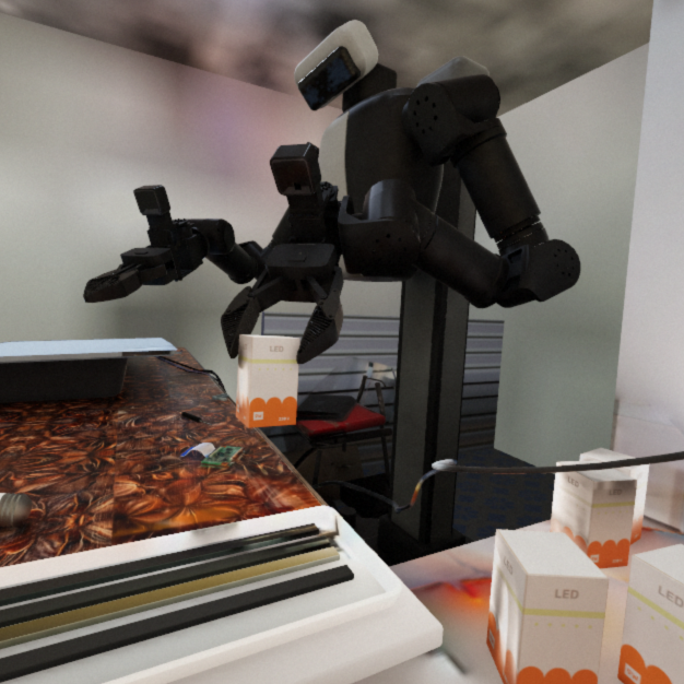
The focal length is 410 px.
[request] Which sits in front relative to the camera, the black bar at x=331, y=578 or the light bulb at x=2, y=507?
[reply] black bar
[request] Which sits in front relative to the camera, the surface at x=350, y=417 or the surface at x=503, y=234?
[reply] surface at x=503, y=234
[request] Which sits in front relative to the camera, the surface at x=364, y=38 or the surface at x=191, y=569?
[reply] surface at x=191, y=569
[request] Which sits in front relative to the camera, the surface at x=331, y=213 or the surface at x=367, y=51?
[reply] surface at x=331, y=213
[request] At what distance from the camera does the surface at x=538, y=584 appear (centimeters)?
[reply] 24.2
